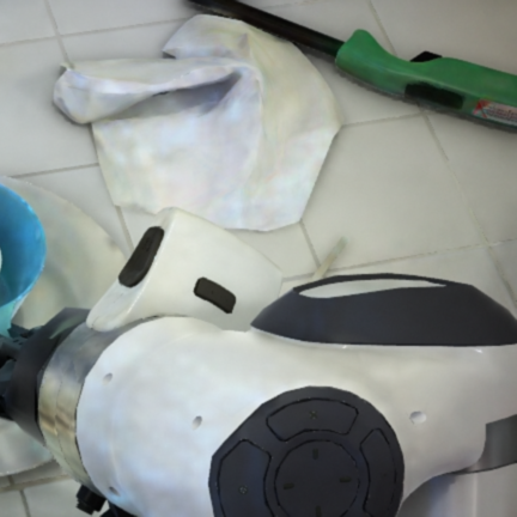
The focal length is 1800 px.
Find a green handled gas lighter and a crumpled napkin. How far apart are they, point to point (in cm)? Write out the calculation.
Green handled gas lighter: at (437, 71), depth ≈ 118.9 cm
Crumpled napkin: at (196, 151), depth ≈ 115.0 cm
Gap across the image ≈ 17.1 cm
Depth gap = 118.9 - 115.0 = 3.9 cm
Distance = sqrt(gap across the image^2 + depth gap^2) = sqrt(17.1^2 + 3.9^2) = 17.5 cm
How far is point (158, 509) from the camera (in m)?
0.684
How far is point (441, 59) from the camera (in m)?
1.196
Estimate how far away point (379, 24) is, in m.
1.243
